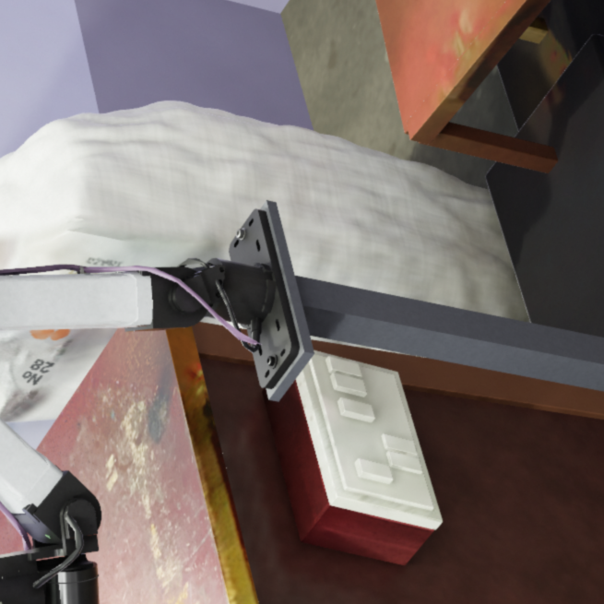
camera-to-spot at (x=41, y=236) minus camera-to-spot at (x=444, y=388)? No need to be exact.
That's about 0.5m.

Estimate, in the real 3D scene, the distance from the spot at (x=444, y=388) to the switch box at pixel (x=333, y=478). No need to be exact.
I'd say 0.4m.

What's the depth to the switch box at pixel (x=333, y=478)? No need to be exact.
It's 3.1m away.

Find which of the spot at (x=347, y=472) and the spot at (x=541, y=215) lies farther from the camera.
the spot at (x=541, y=215)

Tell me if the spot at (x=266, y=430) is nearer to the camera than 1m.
no

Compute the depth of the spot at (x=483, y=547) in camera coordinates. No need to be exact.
I'd say 3.3m.

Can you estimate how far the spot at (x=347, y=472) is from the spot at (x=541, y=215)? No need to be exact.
Approximately 1.2m.

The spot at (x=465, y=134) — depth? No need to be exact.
Its depth is about 4.2m.

